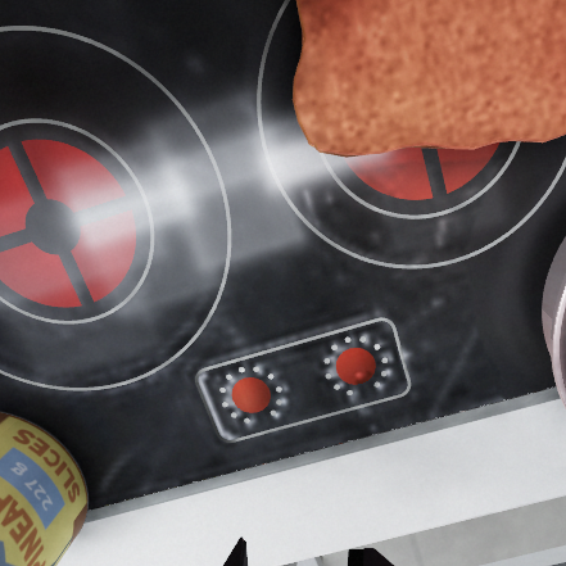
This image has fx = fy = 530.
Is the separation between point x=208, y=311 and the camera under 91 mm? nope
From point x=231, y=440, how far is point x=3, y=200? 102 mm
camera to point x=107, y=297 distance pls 173 mm
Compute the depth of point x=179, y=404 in camera coordinates. 179 mm
